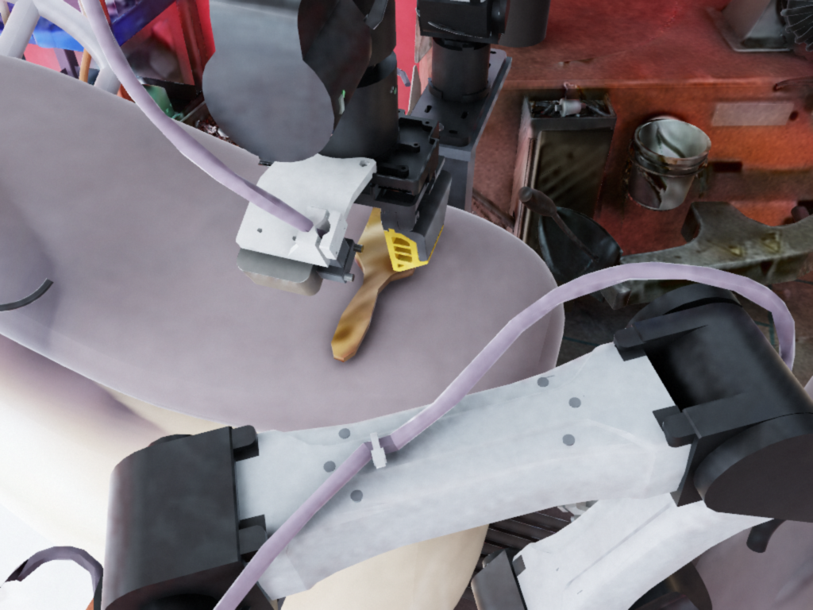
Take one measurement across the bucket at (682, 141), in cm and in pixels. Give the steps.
Physical size: about 12.5 cm
Edges: (633, 146), (711, 146)
Apparent size = 711 - 633 = 78 px
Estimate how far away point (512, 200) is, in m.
1.421
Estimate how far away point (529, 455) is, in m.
0.314
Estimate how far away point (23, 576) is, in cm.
42.9
